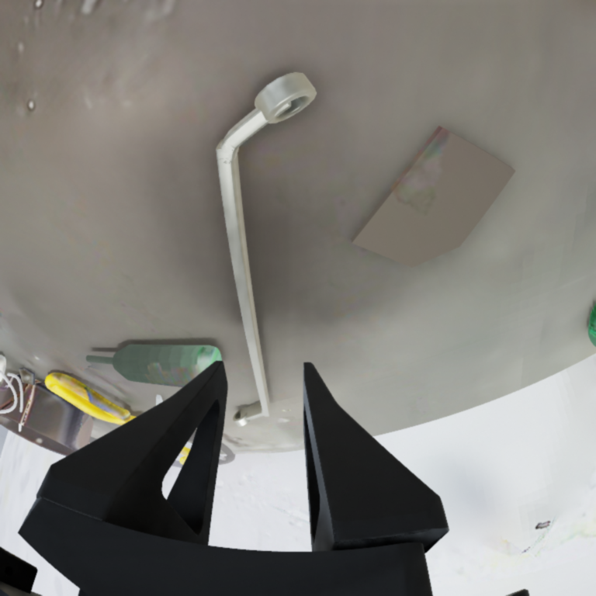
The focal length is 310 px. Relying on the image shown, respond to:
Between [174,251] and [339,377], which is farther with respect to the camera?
[339,377]

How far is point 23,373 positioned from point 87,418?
0.242 ft

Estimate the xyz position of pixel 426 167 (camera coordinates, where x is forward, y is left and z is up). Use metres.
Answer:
(0.078, -0.037, 0.038)

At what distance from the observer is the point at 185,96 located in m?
0.065

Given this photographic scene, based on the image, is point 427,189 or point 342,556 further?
point 427,189

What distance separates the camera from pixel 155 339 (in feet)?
0.471

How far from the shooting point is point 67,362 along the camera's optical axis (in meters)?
0.167

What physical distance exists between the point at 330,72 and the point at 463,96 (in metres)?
0.037

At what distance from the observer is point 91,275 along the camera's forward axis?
11.0 centimetres

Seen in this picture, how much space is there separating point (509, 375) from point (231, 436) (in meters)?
0.224

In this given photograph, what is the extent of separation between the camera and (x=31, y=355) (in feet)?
0.540

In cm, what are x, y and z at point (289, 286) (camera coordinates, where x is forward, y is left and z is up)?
(11.7, 0.3, 0.4)

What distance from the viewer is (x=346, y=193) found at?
3.49 inches

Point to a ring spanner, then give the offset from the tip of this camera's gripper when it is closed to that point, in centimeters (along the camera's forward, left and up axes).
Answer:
[272, 98], offset (-5.9, -0.7, 7.2)

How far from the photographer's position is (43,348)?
6.11 inches

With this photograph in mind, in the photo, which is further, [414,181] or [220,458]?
[220,458]

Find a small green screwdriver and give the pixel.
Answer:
(142, 367)

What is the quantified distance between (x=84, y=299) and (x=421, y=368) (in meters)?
0.182

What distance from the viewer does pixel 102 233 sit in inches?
3.78

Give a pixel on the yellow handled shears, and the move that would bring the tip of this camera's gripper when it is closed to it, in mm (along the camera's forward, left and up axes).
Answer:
(118, 415), offset (83, 125, -61)
